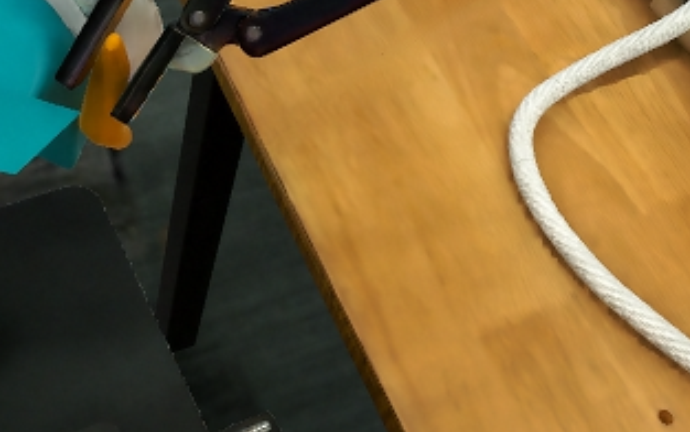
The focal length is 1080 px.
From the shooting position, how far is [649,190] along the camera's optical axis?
2.419 ft

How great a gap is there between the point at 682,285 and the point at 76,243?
37.9 cm

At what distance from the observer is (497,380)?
0.64 m

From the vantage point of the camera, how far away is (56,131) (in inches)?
14.18

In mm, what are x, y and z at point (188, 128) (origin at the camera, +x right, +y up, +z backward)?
(-148, 82, -1012)

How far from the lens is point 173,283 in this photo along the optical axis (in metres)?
1.23

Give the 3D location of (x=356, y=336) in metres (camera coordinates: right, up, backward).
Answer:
(0.006, -0.070, -0.635)

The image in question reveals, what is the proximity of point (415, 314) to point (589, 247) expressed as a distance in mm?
131

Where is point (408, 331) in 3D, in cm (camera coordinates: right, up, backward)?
(3.7, -6.8, -64.2)

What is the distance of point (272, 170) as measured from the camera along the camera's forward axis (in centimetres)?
68.7

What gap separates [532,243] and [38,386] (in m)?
0.32

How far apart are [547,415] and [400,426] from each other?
0.288 feet

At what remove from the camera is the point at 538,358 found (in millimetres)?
652

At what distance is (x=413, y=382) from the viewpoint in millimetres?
626

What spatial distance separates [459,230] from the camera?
688 mm

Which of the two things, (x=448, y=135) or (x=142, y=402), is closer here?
(x=142, y=402)

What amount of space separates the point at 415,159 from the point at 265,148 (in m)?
0.10

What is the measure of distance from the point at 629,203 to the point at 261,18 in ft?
1.44

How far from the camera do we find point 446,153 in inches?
28.24
